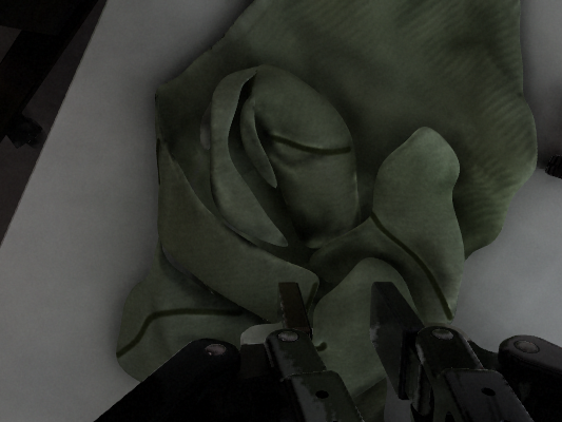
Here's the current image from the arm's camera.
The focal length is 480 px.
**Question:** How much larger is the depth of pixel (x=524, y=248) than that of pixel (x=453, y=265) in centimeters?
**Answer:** 6.0 centimeters

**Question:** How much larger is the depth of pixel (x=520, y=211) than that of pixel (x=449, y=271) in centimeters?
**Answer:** 5.2 centimeters

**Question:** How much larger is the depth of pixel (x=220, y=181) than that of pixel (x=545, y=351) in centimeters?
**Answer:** 12.9 centimeters

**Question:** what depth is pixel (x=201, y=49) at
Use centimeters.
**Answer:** 28.4 centimeters

